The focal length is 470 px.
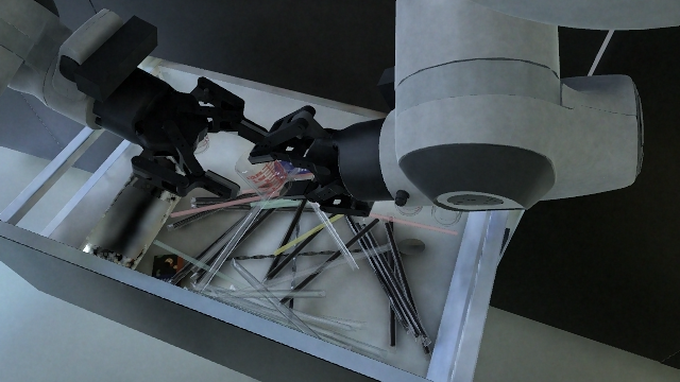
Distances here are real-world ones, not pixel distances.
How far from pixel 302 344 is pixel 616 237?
436 mm

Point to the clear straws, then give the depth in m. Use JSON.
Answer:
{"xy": [316, 205], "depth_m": 0.644}

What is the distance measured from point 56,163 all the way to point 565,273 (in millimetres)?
722

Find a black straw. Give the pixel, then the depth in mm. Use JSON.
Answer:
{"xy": [179, 223], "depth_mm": 658}

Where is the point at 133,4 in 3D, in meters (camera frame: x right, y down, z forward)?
(-0.262, -0.237, 0.595)

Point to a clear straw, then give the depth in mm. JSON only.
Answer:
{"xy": [254, 307], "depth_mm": 567}

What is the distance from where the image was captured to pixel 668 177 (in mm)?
498

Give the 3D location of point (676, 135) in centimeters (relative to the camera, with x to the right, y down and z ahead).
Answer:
(32.8, -5.4, 45.7)

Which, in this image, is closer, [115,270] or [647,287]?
[115,270]

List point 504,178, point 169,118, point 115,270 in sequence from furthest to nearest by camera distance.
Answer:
1. point 169,118
2. point 115,270
3. point 504,178

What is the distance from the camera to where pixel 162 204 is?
0.633m

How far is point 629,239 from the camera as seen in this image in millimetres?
592

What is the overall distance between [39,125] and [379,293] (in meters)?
0.818

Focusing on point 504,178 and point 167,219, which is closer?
point 504,178

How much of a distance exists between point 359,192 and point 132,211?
1.124 ft

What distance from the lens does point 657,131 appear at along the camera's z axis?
1.512 ft

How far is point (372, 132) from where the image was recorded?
39.9 cm

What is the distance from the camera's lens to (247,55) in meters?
0.590

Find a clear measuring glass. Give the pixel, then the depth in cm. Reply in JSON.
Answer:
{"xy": [274, 186], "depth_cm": 50.8}

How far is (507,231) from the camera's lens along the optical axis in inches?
27.19

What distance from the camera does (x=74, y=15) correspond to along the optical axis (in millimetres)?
654
